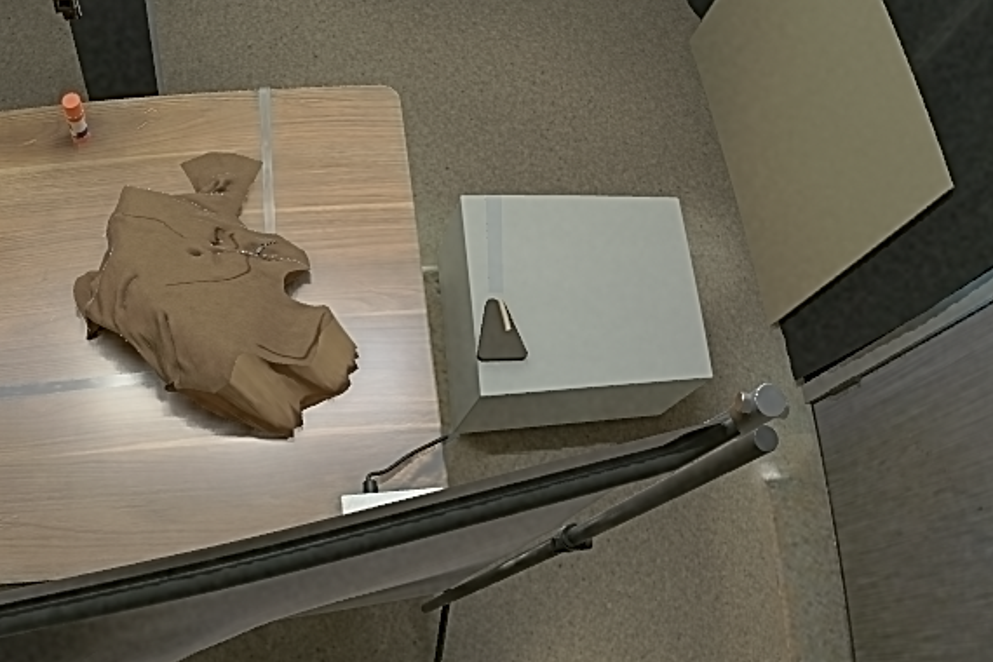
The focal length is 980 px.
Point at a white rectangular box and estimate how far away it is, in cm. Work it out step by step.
Location: (558, 297)
Endpoints: (442, 316), (698, 293)
Size in pixels = sqrt((698 - 442)^2 + (316 - 293)^2) = 257 px
True size ≈ 58.8 cm
Depth = focal length * true size / size in pixels = 980 * 58.8 / 257 = 224.2 cm
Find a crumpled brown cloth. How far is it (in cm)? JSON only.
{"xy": [201, 344], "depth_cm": 123.9}
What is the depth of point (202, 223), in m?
1.336
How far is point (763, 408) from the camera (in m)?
0.554
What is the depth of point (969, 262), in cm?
169.6
